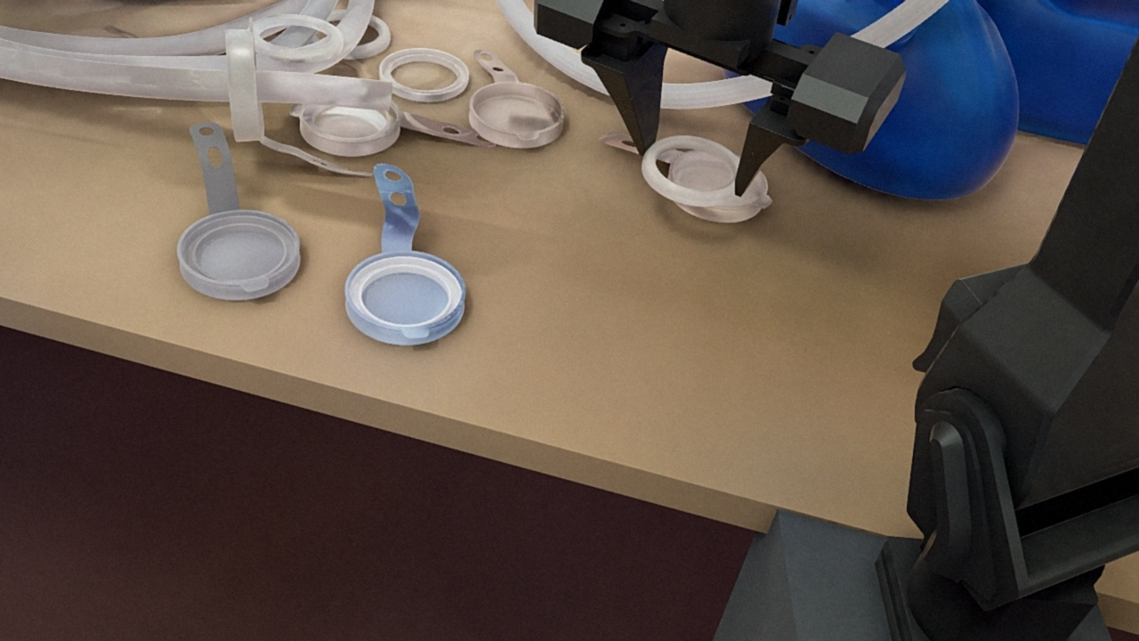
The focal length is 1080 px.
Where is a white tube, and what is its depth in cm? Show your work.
Position in the image: (147, 74)
Opposite edges: (56, 88), (392, 88)
Size in the image = 392 - 56 = 336 px
Real size: about 18.8 cm
Distance from the camera = focal length * real size / size in the image = 1080 * 18.8 / 336 = 60.4 cm
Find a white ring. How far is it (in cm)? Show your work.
Position in the image: (433, 95)
Opposite edges: (379, 75), (468, 75)
Size in the image = 468 - 379 = 89 px
Real size: about 6.0 cm
Distance from the camera = focal length * real size / size in the image = 1080 * 6.0 / 89 = 72.8 cm
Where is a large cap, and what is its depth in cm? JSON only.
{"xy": [222, 179], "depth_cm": 57.0}
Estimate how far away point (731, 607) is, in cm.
56.1
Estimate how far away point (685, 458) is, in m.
0.51
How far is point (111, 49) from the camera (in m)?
0.67
